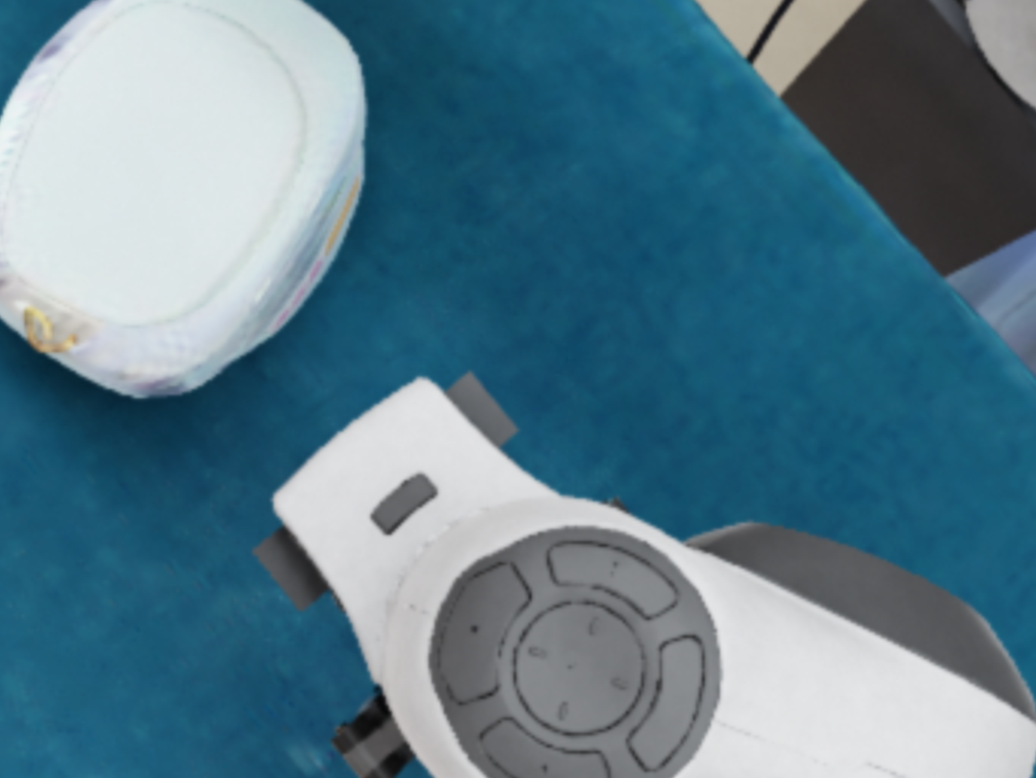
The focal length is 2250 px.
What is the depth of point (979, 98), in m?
1.059
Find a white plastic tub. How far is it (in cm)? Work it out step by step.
Position in the image: (171, 229)
Edges: (15, 85), (328, 264)
Span in pixels = √((328 - 15)² + (264 - 85)²) = 361 px
Actual span ≈ 14.5 cm
Depth = focal length × actual span / span in pixels = 2250 × 14.5 / 361 = 90.4 cm
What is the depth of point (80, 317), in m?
0.877
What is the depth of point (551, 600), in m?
0.548
